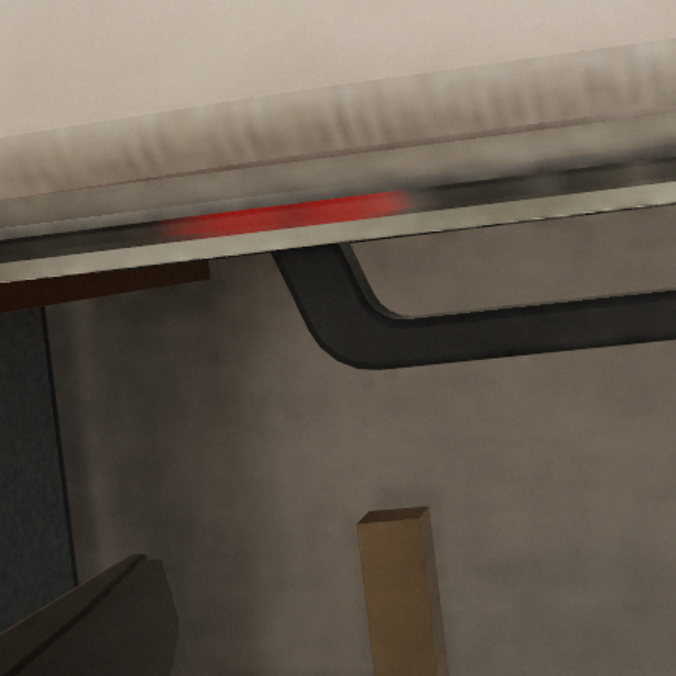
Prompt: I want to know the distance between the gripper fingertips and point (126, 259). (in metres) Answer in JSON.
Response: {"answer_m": 0.085}

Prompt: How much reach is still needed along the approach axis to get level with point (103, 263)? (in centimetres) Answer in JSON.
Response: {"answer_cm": 6.6}

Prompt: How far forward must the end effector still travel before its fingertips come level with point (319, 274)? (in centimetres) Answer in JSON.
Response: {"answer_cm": 9.0}

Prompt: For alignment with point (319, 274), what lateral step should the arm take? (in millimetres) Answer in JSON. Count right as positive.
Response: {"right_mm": -27}

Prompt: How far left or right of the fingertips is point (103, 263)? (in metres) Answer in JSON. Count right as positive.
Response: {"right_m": -0.053}

